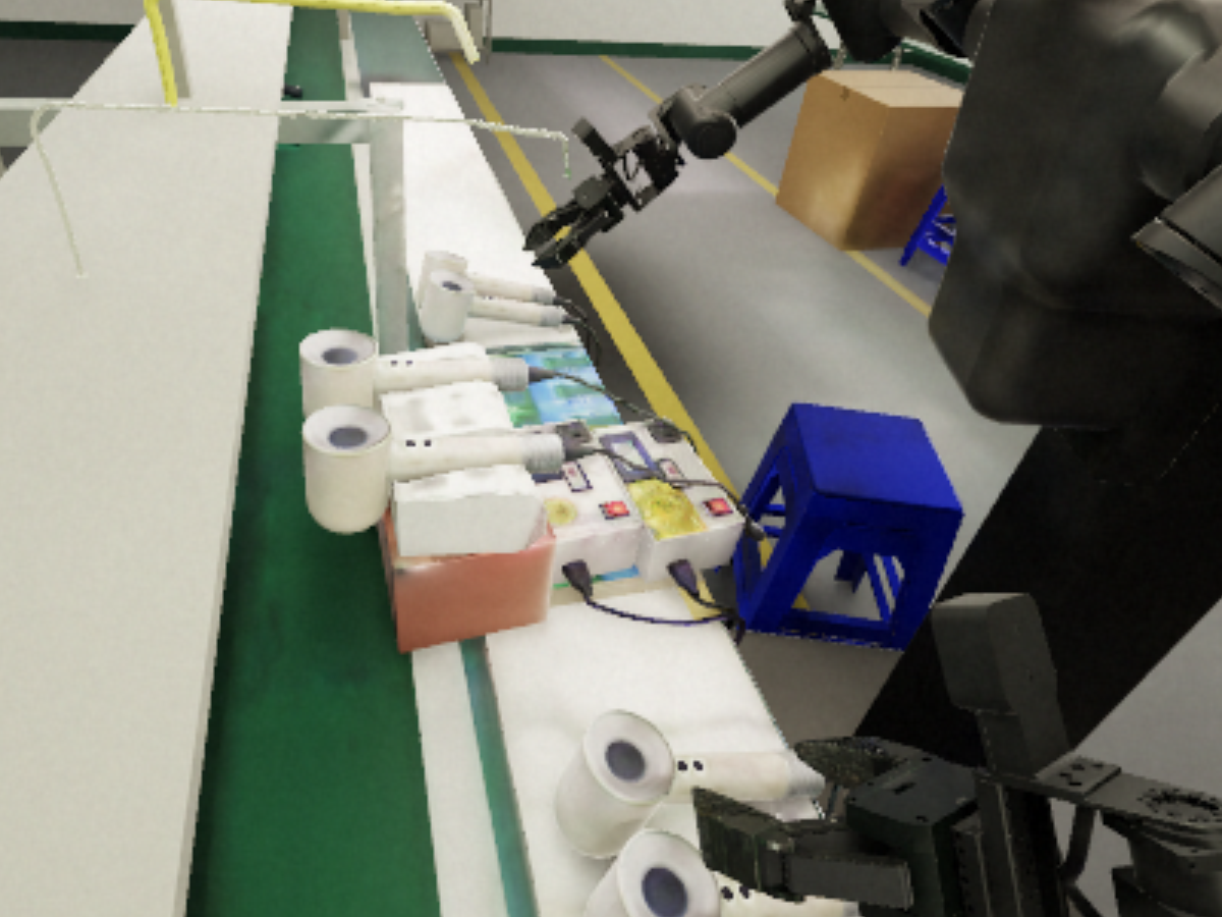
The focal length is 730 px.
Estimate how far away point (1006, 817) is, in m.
0.32
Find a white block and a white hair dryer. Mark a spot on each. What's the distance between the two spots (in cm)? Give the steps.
White block: at (435, 508), depth ≈ 67.2 cm
White hair dryer: at (349, 493), depth ≈ 65.5 cm
Offset in the image plane ≈ 7.5 cm
Depth offset = 67.2 - 65.5 = 1.7 cm
Distance = sqrt(offset in the image plane^2 + depth offset^2) = sqrt(7.5^2 + 1.7^2) = 7.7 cm
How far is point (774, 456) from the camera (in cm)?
165.5
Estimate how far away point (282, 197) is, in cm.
169.0
